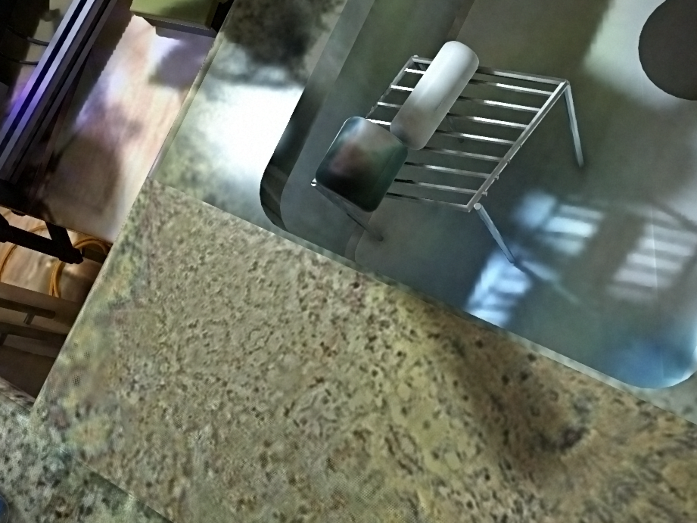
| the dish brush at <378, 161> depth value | 57.0 centimeters. |
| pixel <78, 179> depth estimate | 77.5 centimeters. |
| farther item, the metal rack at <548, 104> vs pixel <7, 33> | Pixel <7, 33>. |
